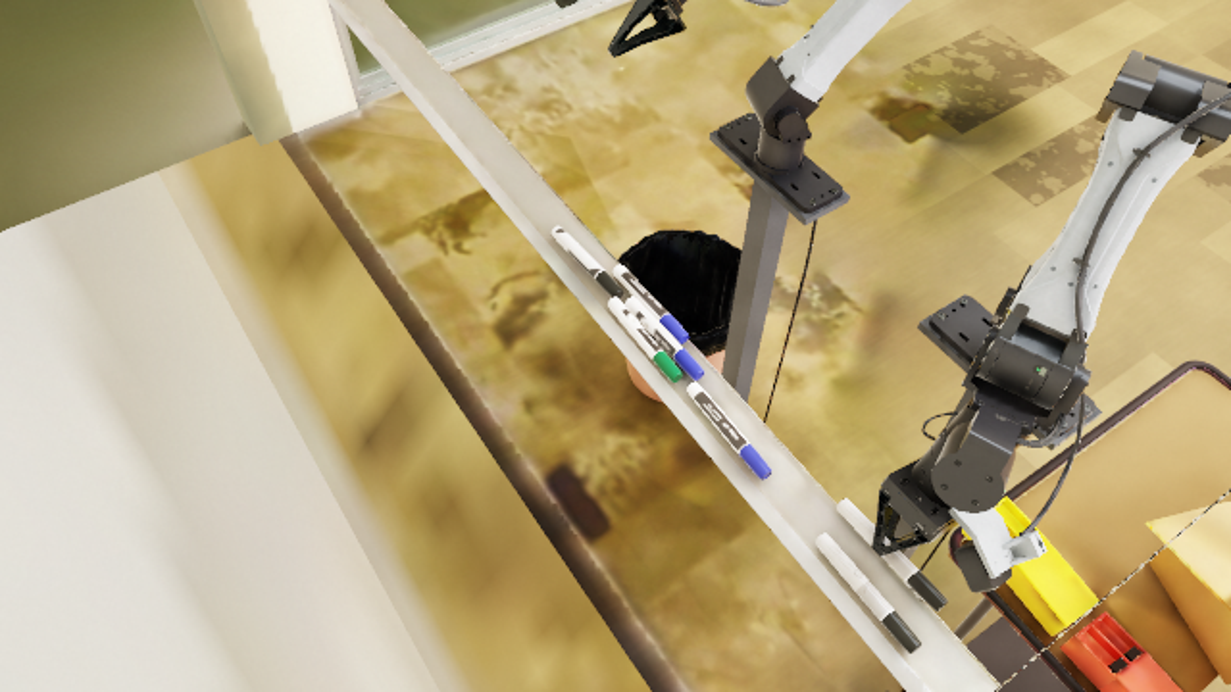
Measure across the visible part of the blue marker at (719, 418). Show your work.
Physical size: about 9.8 cm
Endpoints: (690, 384), (743, 447)
Apparent size = sqrt((743 - 690)^2 + (447 - 384)^2) = 82 px
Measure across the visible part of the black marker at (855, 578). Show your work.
Physical size: about 9.8 cm
Endpoints: (819, 536), (886, 614)
Apparent size = sqrt((886 - 819)^2 + (614 - 536)^2) = 103 px
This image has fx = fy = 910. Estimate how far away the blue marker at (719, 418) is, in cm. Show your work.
Depth = focal length * physical size / apparent size = 910 * 9.8 / 82 = 108.8 cm
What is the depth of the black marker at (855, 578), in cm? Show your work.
Depth = focal length * physical size / apparent size = 910 * 9.8 / 103 = 86.6 cm
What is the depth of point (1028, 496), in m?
1.065
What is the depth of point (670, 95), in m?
2.633
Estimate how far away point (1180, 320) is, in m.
2.142
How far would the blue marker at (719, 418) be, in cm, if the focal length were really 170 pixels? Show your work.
Depth = focal length * physical size / apparent size = 170 * 9.8 / 82 = 20.3 cm
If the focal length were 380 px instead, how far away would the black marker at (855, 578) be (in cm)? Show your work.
Depth = focal length * physical size / apparent size = 380 * 9.8 / 103 = 36.2 cm
